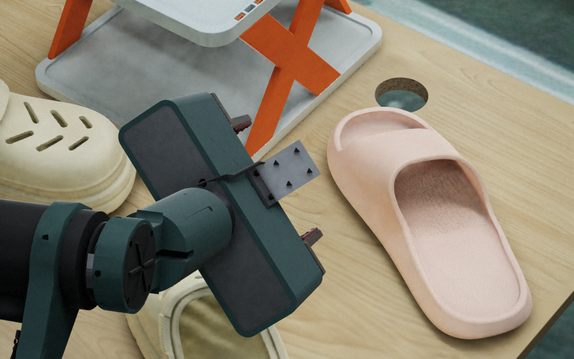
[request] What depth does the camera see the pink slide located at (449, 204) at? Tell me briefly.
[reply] 1.259 m.
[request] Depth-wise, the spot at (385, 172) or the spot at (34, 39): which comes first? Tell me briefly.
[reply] The spot at (385, 172), I think.
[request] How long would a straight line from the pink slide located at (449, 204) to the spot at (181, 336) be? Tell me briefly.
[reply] 0.263 m
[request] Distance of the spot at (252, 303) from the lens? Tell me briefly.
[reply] 0.919 m.
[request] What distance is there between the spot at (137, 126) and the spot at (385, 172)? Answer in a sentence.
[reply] I get 0.344 m.
